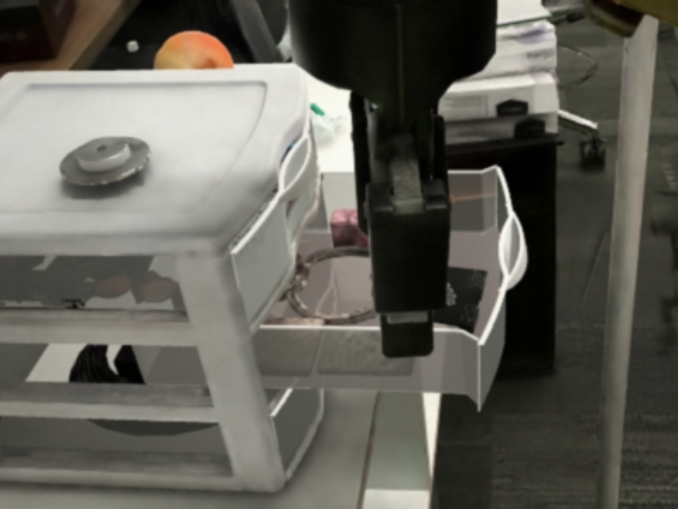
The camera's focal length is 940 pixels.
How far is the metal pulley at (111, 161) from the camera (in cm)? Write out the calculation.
Actual span ≈ 4.5 cm
Edge pixels: (61, 161), (148, 161)
Apparent span = 148 − 61 = 87 px
Distance from the camera = focal length × actual span / apparent span = 940 × 4.5 / 87 = 48.6 cm
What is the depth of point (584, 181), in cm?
233.0
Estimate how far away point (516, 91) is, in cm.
140.9
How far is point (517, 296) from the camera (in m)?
1.68
